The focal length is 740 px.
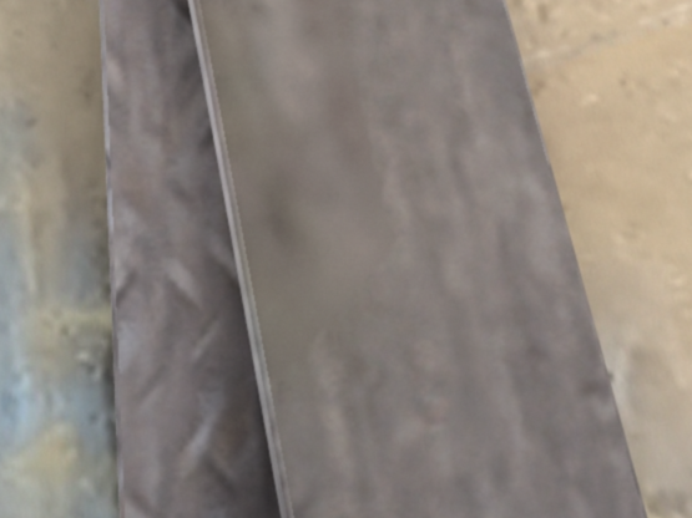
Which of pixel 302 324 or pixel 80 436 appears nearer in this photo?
pixel 302 324

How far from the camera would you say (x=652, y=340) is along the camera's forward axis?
0.227 metres

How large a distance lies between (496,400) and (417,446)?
1.9 cm

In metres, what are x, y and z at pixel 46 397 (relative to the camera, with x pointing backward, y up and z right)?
(-0.192, -0.038, -0.081)

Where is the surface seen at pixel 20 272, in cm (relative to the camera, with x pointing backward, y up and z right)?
(-19.8, -0.4, -9.2)

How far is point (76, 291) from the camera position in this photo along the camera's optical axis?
200 mm

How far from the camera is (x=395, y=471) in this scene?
0.488 ft

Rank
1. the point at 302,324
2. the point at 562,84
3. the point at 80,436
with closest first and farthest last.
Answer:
the point at 302,324
the point at 80,436
the point at 562,84

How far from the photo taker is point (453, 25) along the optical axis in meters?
0.172

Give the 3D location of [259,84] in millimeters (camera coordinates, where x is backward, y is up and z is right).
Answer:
(-161, 39, -19)

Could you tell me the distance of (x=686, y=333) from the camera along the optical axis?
23.0 centimetres

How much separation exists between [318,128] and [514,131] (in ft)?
0.144

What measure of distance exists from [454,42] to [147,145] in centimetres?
7.5

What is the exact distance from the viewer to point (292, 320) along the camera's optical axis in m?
0.151

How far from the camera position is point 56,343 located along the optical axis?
0.196 m

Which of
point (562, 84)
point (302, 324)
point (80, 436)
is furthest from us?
point (562, 84)

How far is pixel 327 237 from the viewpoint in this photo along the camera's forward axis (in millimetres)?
156

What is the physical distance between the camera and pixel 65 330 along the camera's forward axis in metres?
0.197

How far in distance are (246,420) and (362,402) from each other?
2.9cm

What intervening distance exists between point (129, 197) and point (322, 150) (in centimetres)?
4.8

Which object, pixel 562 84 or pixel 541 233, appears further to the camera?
pixel 562 84

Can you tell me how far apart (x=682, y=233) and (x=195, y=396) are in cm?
15.8

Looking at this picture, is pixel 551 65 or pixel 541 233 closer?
pixel 541 233
